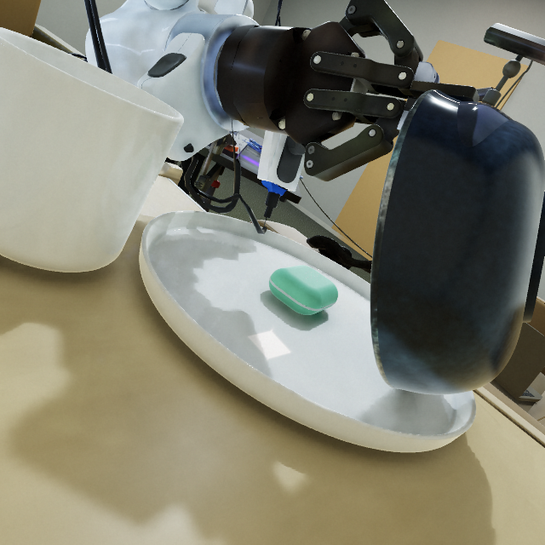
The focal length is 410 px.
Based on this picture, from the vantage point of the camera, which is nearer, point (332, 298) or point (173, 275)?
point (173, 275)

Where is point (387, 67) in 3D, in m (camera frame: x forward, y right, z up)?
(0.257, 0.072, 0.129)

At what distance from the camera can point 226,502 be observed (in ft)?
0.48

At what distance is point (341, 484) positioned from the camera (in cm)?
18.1

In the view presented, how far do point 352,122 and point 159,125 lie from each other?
15.1 cm

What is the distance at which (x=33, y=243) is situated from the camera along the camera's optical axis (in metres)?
0.19

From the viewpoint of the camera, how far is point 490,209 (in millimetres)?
177

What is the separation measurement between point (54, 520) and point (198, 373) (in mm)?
92

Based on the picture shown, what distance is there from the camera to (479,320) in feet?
0.61

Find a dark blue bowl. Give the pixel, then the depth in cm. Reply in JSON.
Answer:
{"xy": [485, 226], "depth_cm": 17.7}

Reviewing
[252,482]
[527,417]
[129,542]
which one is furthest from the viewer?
[527,417]

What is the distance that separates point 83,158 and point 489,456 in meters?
0.29

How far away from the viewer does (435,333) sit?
19.0 cm

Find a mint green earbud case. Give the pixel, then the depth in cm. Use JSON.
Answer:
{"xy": [301, 283], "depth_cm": 28.8}

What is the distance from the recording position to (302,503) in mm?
161

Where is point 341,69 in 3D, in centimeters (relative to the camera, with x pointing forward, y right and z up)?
(26.9, 4.6, 13.4)

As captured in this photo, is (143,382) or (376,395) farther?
(376,395)

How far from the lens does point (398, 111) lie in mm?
256

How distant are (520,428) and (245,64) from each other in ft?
1.16
